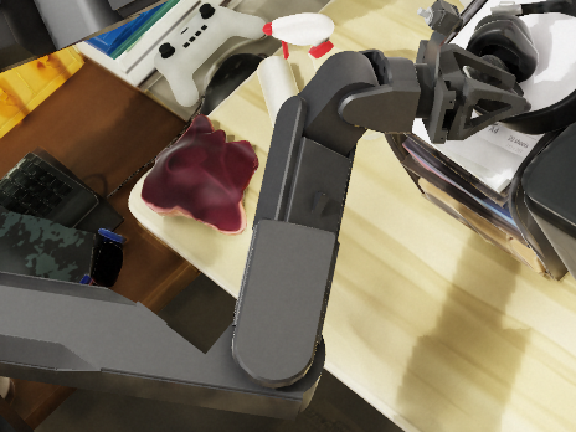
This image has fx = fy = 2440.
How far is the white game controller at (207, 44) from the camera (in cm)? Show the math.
Actual span ≈ 13.7 cm
Opposite edges: (169, 83), (240, 12)
Apparent span = √((240 − 169)² + (83 − 12)²) = 100 px
Depth = focal length × actual span ÷ apparent span = 2440 × 13.7 ÷ 100 = 334.3 cm
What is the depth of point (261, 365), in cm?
233.2
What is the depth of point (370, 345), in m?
2.75
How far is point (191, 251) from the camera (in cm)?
300.2
